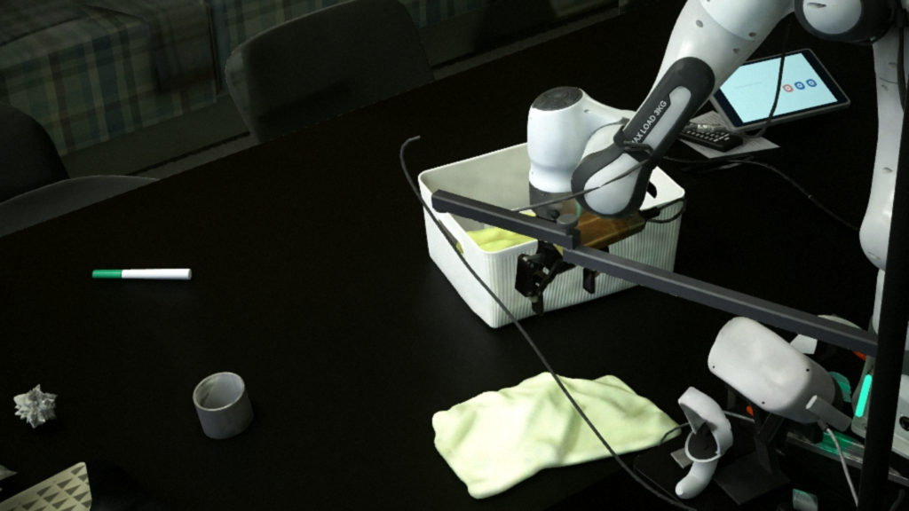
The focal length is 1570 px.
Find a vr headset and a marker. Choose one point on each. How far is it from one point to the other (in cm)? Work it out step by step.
Vr headset: pixel (759, 363), depth ≈ 207.4 cm
Marker: pixel (105, 275), depth ≈ 281.2 cm
Gap in the image plane ≈ 103.5 cm
Depth gap = 281.2 - 207.4 = 73.8 cm
Distance = √(gap in the image plane² + depth gap²) = √(103.5² + 73.8²) = 127.1 cm
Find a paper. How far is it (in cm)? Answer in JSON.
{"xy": [756, 144], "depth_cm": 309.7}
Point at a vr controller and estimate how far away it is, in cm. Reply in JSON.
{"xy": [704, 431], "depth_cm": 217.7}
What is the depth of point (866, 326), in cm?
258.2
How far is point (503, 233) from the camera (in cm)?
272.6
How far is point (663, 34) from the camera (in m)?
3.54
